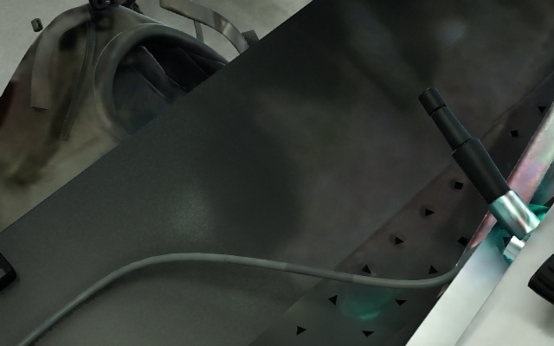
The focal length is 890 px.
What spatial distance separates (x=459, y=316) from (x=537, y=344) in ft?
0.314

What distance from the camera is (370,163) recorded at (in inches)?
21.11

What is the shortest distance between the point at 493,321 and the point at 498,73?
0.901ft

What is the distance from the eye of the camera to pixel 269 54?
0.582 meters

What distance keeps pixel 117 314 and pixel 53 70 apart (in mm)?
491

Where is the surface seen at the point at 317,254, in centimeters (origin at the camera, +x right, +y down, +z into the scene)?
(2.3, 4.7, 50.6)

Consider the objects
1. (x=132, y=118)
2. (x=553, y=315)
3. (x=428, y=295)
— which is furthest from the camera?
(x=132, y=118)

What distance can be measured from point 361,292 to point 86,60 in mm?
517

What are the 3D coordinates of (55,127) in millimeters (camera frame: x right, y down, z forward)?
(-231, -47, 925)

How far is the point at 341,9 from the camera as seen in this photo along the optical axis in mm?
599

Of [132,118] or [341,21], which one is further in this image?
[132,118]

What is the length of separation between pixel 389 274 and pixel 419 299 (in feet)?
0.070

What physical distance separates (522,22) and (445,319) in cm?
26.2

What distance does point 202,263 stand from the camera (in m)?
0.507

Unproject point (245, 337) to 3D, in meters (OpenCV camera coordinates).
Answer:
(-0.017, 0.090, 0.483)

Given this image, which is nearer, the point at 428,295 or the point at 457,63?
the point at 428,295

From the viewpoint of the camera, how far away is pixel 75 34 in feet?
3.050

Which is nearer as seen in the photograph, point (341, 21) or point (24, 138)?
point (341, 21)

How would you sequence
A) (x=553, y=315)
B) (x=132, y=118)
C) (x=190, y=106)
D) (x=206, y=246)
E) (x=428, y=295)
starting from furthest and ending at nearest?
(x=132, y=118), (x=190, y=106), (x=206, y=246), (x=428, y=295), (x=553, y=315)

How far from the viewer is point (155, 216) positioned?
52.3cm

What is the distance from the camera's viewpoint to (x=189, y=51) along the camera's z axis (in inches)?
38.67

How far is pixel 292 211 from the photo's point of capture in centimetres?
52.1

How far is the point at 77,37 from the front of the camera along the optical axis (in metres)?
0.926
